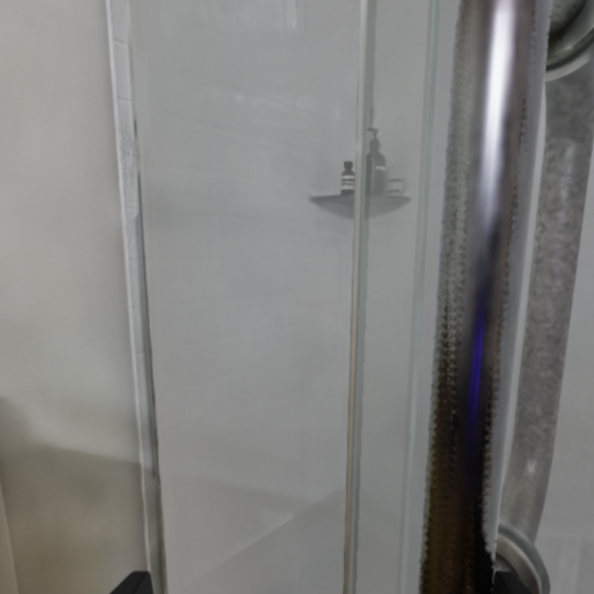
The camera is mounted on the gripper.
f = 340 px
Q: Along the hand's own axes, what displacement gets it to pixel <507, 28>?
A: 36 millimetres to the right, 128 millimetres up, 6 millimetres forward
